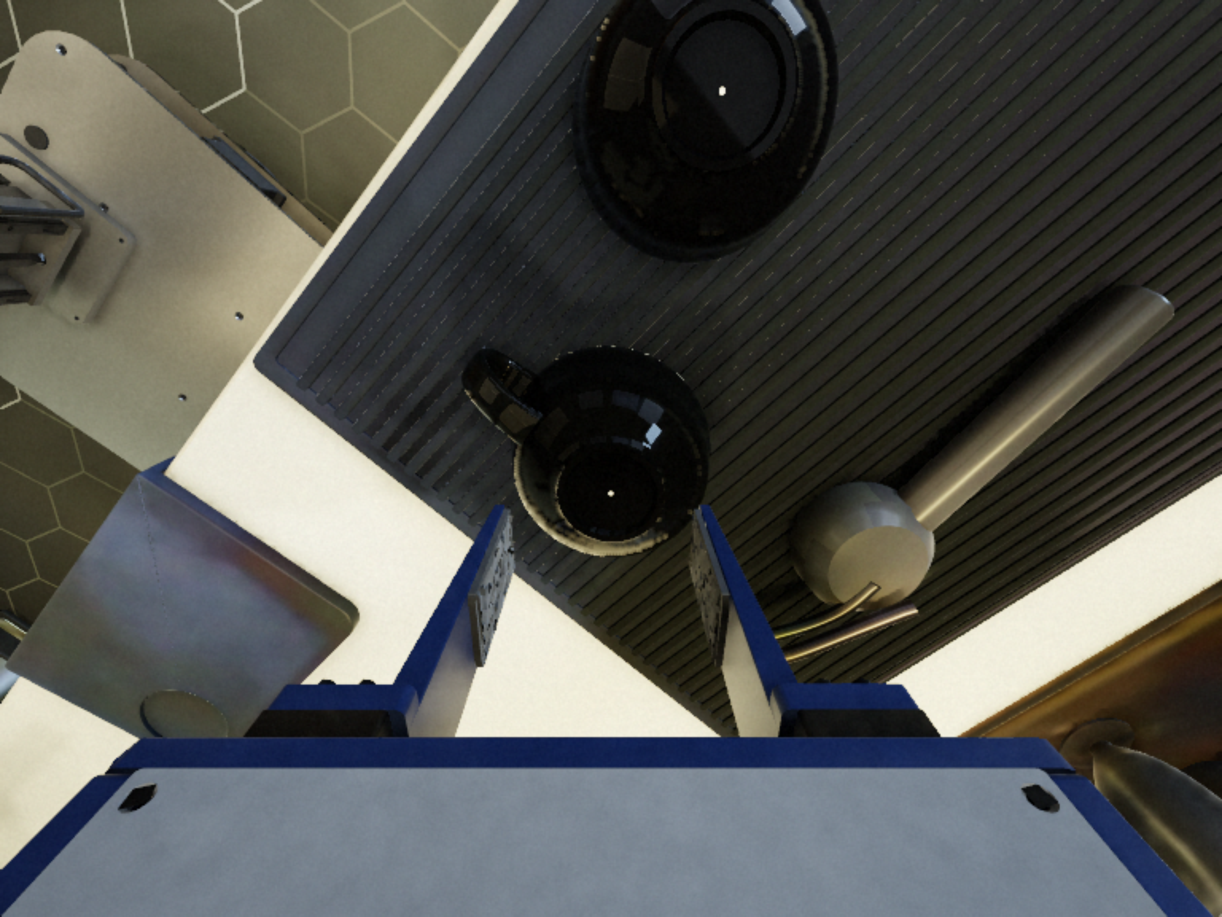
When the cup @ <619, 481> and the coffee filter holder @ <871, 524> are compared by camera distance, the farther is the coffee filter holder.
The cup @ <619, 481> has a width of four inches.
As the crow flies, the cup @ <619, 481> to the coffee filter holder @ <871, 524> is five inches.
